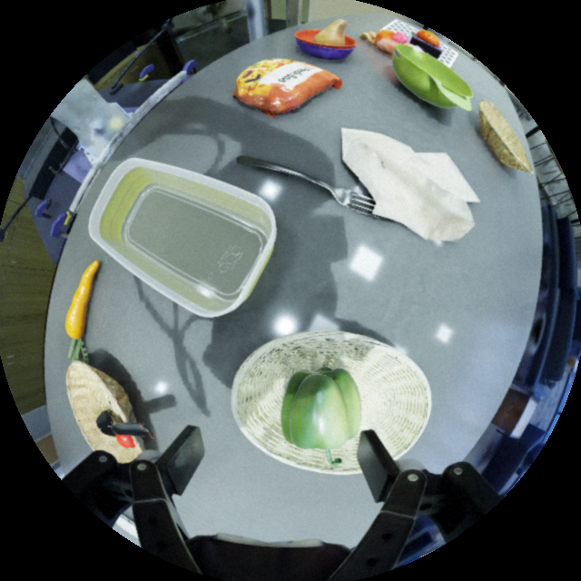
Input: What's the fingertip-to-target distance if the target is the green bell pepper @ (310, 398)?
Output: 6.3 cm.
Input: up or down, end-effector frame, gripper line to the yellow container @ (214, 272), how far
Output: 10.9 cm up.
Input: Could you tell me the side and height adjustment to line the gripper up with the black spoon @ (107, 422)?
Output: 31.5 cm to the left / 14.3 cm down.
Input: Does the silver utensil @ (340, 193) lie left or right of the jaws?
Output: Right.
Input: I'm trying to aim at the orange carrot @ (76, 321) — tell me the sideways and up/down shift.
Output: 32.9 cm to the left / 3.9 cm up.
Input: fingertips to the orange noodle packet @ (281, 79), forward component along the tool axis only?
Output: 7.4 cm.
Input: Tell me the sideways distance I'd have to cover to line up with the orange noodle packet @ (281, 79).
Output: 0.7 cm to the left.
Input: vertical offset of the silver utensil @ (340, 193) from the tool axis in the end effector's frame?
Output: 20.6 cm up.
